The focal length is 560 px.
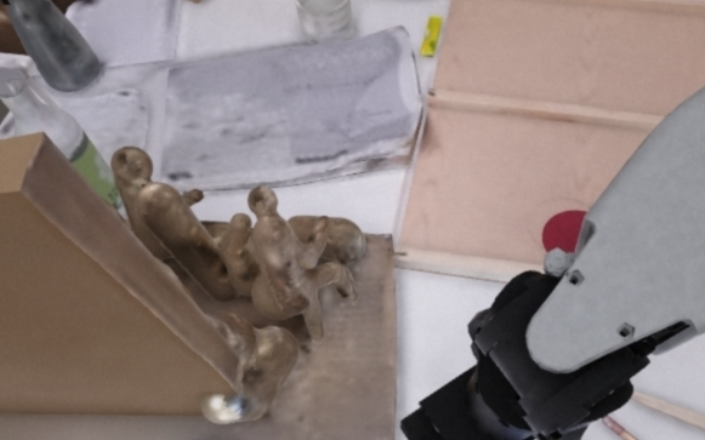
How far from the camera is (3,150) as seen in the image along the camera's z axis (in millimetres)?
293

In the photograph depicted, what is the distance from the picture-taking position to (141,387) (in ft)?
1.659

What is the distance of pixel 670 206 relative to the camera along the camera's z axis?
0.729 feet

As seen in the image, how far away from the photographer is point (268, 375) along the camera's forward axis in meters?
0.543

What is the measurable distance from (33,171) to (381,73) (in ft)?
2.064

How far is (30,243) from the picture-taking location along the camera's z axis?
31.4 centimetres

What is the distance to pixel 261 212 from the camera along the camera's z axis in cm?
53.4

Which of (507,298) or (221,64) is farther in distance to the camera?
(221,64)

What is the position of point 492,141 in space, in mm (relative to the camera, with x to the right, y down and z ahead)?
(201, -102, 785)

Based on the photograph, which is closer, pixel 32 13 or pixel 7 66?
pixel 7 66

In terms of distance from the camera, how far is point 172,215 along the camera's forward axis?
0.579 metres

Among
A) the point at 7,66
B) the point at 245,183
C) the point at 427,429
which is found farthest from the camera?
the point at 245,183

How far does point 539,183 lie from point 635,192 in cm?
51.9

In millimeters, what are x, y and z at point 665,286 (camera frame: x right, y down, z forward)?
(129, 28, 212)

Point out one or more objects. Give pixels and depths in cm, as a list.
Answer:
- dark grey bottle (77,73): 92.1 cm
- white paper sheet (134,17): 103.4 cm
- white papers (226,106): 85.7 cm

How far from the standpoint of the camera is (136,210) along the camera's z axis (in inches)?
22.88

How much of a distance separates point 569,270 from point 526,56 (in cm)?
72.9

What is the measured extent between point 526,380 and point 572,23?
822mm
